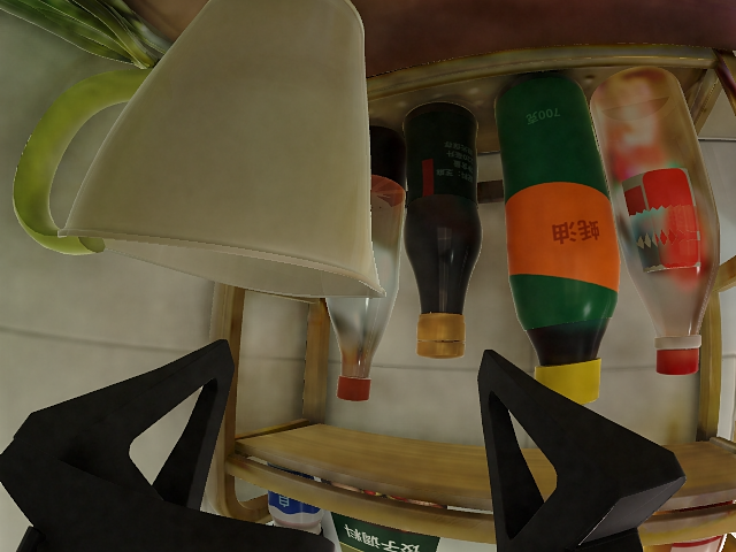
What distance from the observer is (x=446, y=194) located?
24.8cm

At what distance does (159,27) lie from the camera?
0.544 feet

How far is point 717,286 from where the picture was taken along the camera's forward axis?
189mm

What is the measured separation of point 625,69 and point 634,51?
0.03m

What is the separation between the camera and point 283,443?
0.26m

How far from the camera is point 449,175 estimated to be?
0.25 m

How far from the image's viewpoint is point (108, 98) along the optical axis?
5.66 inches

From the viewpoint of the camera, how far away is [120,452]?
0.196 ft

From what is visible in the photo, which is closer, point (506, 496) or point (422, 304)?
point (506, 496)

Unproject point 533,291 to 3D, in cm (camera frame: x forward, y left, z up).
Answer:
(20.2, -10.0, -0.9)

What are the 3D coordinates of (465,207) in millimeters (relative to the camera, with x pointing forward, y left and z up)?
(247, -70, 49)

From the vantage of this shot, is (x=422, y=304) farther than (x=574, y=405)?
Yes

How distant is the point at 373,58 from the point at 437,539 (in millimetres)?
348

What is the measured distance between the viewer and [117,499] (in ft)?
0.13

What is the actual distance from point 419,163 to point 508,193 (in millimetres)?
72

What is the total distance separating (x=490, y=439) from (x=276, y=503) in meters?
0.22

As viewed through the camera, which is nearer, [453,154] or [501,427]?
[501,427]
